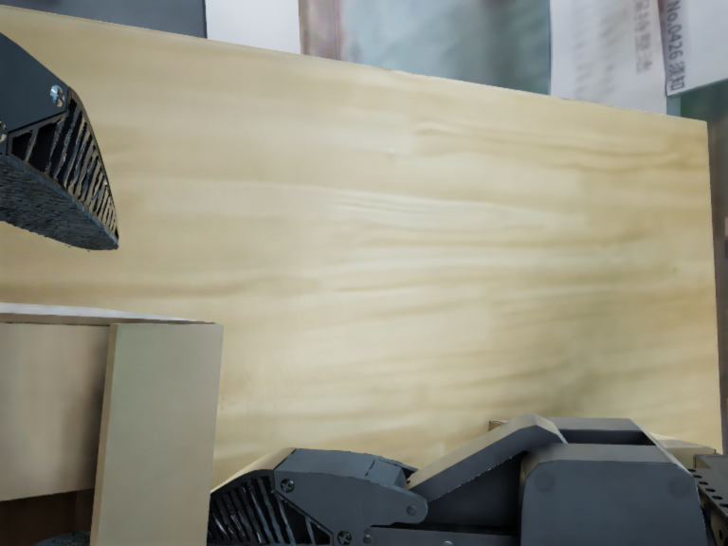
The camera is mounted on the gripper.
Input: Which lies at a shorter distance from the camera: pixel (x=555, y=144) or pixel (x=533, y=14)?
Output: pixel (x=555, y=144)
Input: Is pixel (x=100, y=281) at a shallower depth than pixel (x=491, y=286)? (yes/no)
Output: Yes
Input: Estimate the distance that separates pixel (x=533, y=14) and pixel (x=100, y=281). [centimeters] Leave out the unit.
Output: 60.2
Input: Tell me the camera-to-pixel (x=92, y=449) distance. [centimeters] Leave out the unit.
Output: 17.1
